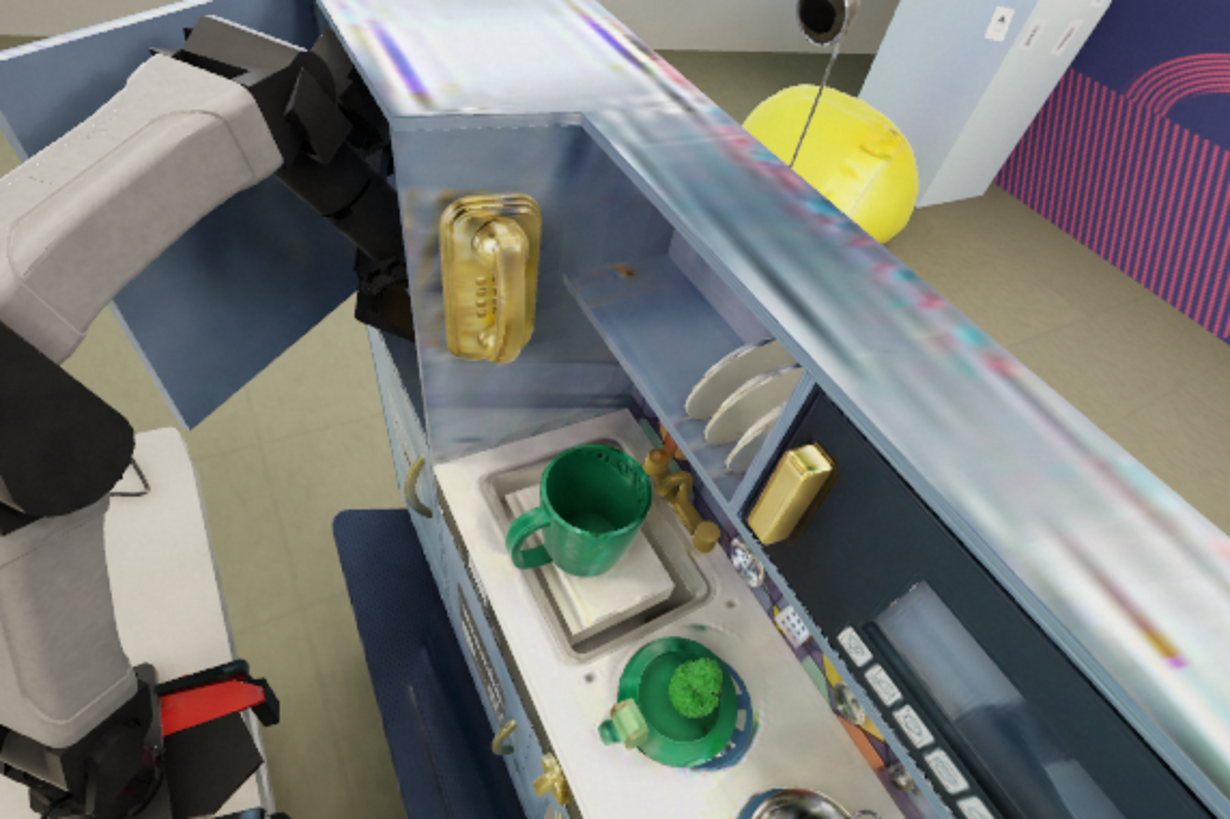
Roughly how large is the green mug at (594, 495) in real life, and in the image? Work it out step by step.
True span ≈ 12.1 cm
Opposite edges: (553, 563), (622, 451)
Span in the image = √((622 − 553)² + (563 − 451)²) = 132 px
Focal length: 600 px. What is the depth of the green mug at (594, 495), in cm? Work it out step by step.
Depth = focal length × true span / span in the image = 600 × 12.1 / 132 = 55.0 cm
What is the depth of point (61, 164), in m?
0.300
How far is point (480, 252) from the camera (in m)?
0.418
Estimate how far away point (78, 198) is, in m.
0.295
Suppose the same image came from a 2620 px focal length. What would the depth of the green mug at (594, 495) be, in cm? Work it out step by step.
Depth = focal length × true span / span in the image = 2620 × 12.1 / 132 = 240.2 cm
